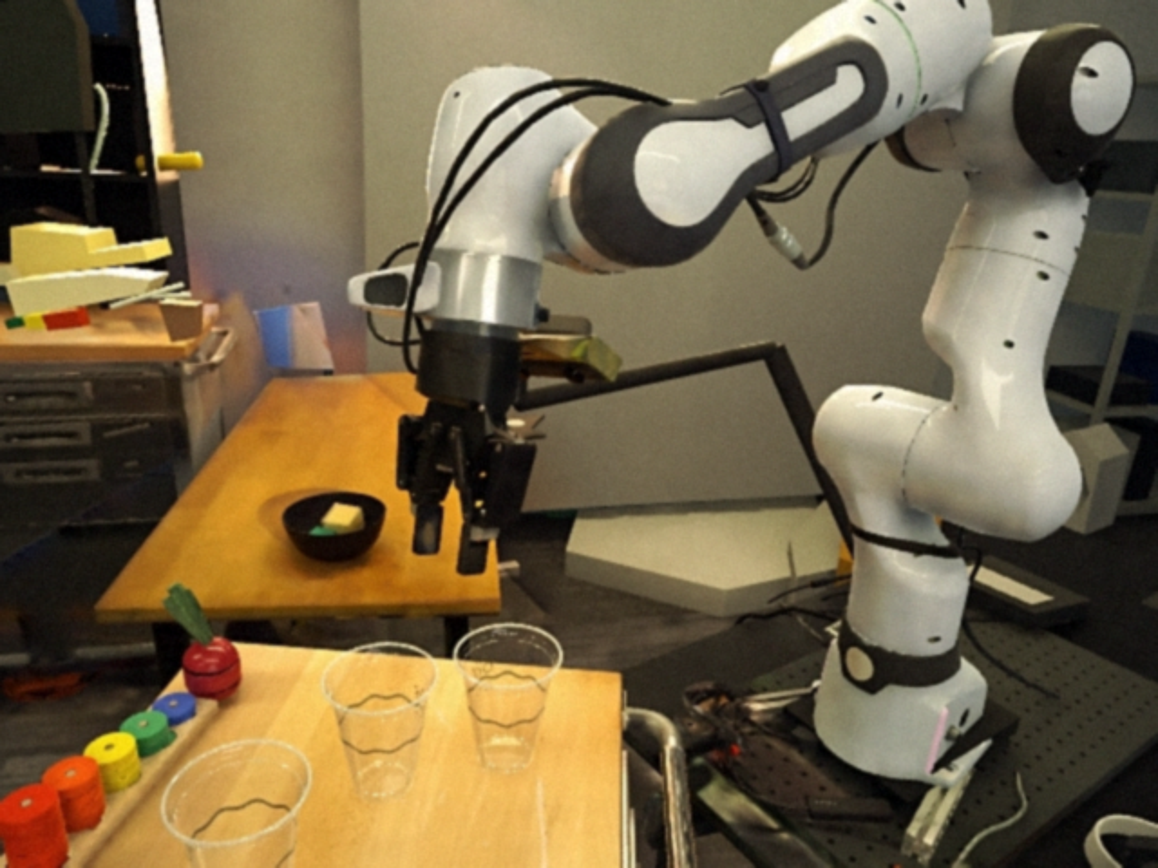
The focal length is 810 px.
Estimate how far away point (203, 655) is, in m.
0.762
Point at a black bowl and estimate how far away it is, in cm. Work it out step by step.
Position in the image: (353, 543)
Edges: (284, 527), (381, 527)
Apparent size = 381 - 284 = 97 px
Actual size ~ 15.4 cm
Depth = focal length * actual size / apparent size = 810 * 15.4 / 97 = 128.6 cm
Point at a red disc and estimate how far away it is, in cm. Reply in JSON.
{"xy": [11, 820], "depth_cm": 56.0}
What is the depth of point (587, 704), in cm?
80.9
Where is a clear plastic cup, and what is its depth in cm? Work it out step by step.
Position in the image: (498, 668)
Edges: (508, 624), (508, 773)
Apparent size = 773 - 624 = 149 px
Actual size ~ 12.8 cm
Depth = focal length * actual size / apparent size = 810 * 12.8 / 149 = 69.6 cm
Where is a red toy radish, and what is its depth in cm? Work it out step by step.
Position in the image: (181, 610)
Edges: (164, 598), (221, 670)
Apparent size = sqrt((221 - 164)**2 + (670 - 598)**2) = 92 px
Actual size ~ 8.6 cm
Depth = focal length * actual size / apparent size = 810 * 8.6 / 92 = 75.7 cm
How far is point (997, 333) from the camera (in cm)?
72.5
